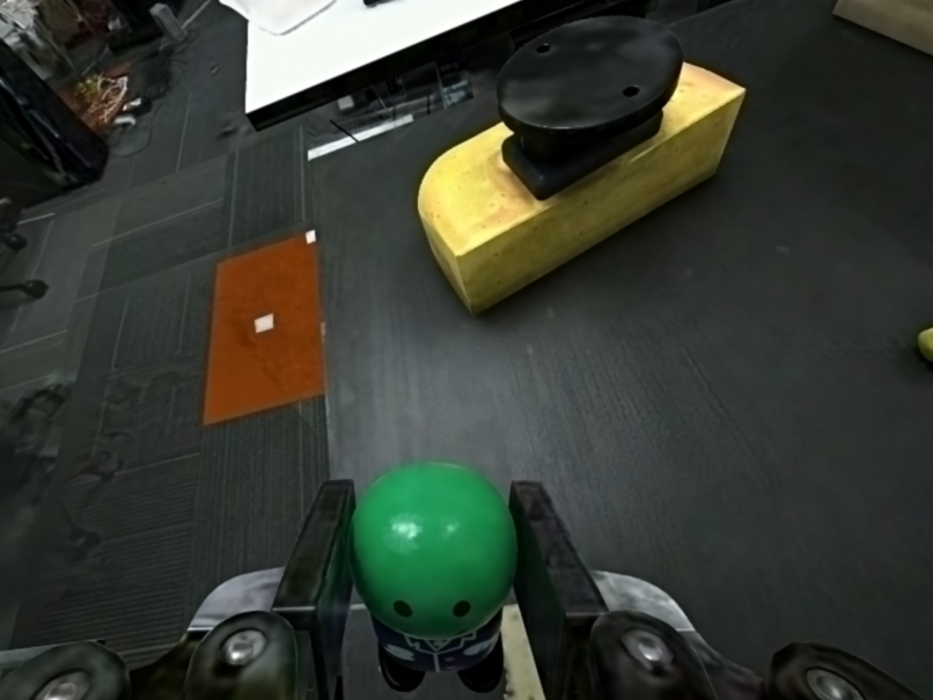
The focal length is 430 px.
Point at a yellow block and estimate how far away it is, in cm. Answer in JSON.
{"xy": [625, 127], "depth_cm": 15.9}
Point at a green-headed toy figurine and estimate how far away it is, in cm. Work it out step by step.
Pixel: (427, 597)
Edges: (351, 576), (513, 579)
Size in pixels = √((513 − 351)² + (579 − 576)²) = 162 px
Real size ≈ 3.0 cm
Depth = focal length × real size ÷ size in pixels = 430 × 3.0 ÷ 162 = 8.0 cm
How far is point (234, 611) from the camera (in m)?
0.065
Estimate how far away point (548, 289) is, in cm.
22.6
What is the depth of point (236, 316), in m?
1.361
